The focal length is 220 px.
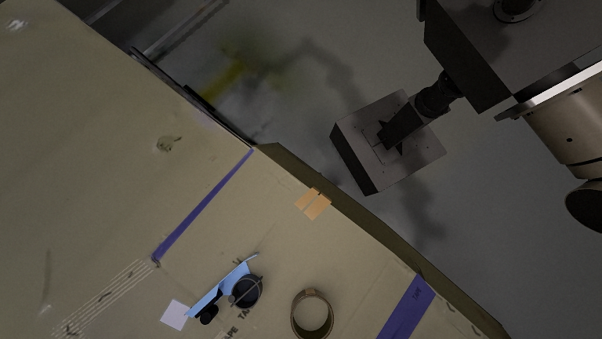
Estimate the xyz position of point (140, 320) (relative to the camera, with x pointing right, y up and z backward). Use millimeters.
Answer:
(-382, -360, -531)

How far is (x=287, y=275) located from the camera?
566mm

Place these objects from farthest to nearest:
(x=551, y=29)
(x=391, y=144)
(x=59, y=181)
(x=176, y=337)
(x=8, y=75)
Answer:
(x=391, y=144), (x=8, y=75), (x=59, y=181), (x=176, y=337), (x=551, y=29)

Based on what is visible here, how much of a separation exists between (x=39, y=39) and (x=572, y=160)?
145.7 centimetres

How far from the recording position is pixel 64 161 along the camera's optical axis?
61.7 cm

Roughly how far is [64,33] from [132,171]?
0.54 metres

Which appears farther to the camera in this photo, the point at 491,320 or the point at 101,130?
the point at 491,320

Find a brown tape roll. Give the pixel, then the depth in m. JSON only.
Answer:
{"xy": [328, 327], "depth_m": 0.509}

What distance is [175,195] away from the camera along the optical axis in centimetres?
60.5

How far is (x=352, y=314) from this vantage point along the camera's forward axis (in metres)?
0.55

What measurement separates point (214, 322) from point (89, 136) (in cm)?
61.4

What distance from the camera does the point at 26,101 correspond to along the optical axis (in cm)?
65.5

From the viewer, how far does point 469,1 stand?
1.471 ft

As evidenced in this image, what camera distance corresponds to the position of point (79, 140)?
2.076 ft

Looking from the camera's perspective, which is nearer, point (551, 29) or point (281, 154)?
point (551, 29)

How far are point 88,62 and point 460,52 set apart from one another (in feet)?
3.44

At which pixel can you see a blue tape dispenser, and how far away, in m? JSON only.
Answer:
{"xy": [244, 286], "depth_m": 0.551}

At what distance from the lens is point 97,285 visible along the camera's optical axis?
0.55 meters

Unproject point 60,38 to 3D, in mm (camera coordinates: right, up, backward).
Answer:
(-766, 416, -711)
